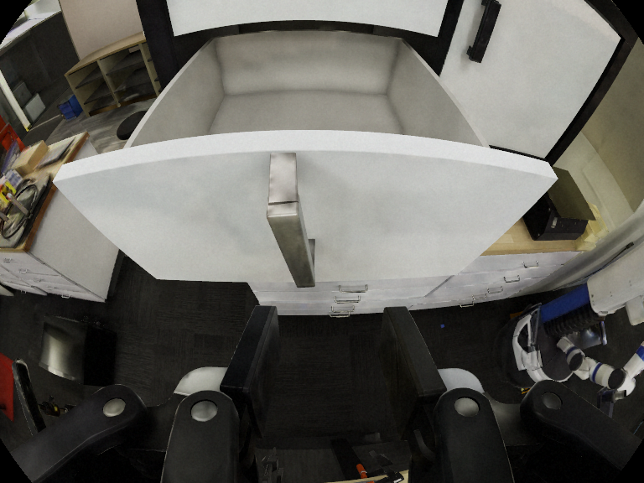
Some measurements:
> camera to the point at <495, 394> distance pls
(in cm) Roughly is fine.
~122 cm.
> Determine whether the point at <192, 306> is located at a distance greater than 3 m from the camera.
No.
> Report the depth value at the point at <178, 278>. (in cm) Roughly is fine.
~24 cm.
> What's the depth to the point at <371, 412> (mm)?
~1202 mm.
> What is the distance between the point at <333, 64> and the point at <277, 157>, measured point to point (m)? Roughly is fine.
~0.35 m.
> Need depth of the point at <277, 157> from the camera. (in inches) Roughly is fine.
~4 in.
